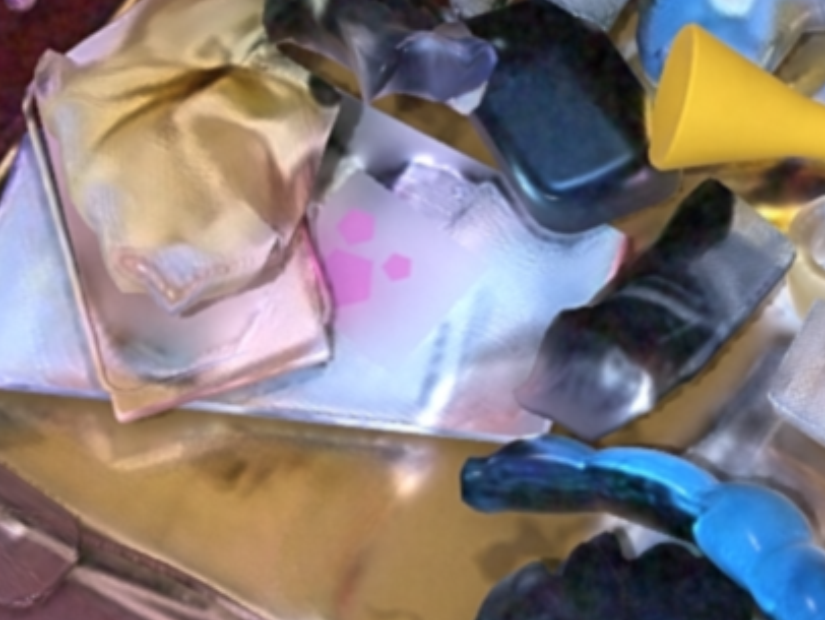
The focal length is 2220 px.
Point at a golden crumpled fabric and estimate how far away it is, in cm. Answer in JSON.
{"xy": [161, 165], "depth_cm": 71.0}
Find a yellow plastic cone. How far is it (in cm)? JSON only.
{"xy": [720, 96], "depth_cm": 69.1}
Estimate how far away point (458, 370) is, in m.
0.71
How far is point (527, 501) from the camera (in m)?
0.68
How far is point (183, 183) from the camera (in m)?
0.71
